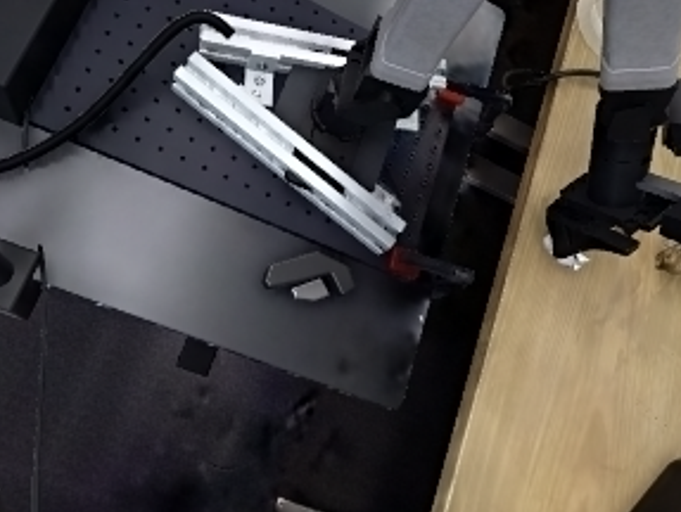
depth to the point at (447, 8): 17.4 inches.
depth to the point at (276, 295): 25.3 inches.
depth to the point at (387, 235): 25.5 inches.
